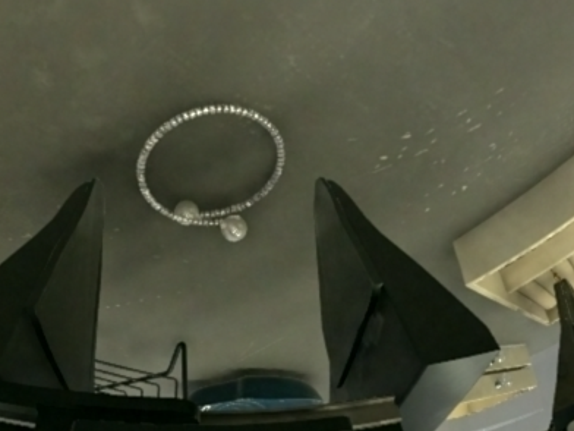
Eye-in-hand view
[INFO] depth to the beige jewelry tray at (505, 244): 21cm
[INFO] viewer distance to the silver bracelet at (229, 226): 17cm
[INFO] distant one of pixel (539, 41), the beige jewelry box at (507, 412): The beige jewelry box at (507, 412)
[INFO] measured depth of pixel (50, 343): 9cm
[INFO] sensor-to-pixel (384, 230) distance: 22cm
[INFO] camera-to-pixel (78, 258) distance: 11cm
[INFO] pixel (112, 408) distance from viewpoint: 6cm
